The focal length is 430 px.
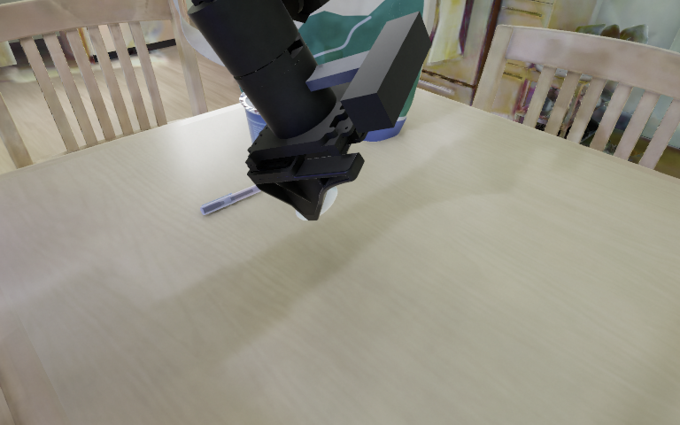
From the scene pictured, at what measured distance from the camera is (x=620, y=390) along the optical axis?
0.336 metres

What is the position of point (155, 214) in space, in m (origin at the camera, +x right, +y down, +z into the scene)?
(-0.214, 0.003, 0.498)

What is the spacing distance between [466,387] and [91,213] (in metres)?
0.439

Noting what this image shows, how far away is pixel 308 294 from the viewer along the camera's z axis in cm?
40.6

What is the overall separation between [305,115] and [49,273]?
1.014ft

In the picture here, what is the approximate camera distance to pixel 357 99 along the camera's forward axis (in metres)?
0.247

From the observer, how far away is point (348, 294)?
0.408 metres

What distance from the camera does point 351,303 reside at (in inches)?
15.71

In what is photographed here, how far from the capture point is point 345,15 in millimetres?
592

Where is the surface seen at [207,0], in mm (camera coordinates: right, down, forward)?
(-81, -130, 263)

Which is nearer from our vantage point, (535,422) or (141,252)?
(535,422)

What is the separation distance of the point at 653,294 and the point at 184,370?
439 millimetres

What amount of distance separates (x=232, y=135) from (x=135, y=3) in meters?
0.609

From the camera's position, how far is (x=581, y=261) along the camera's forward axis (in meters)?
0.455

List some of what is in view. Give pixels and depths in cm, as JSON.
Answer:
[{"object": "chair", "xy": [613, 62], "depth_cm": 78.3}]

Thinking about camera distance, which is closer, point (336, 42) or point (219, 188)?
point (219, 188)

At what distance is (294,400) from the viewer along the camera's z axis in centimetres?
32.1

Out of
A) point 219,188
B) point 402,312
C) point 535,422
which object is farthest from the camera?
point 219,188
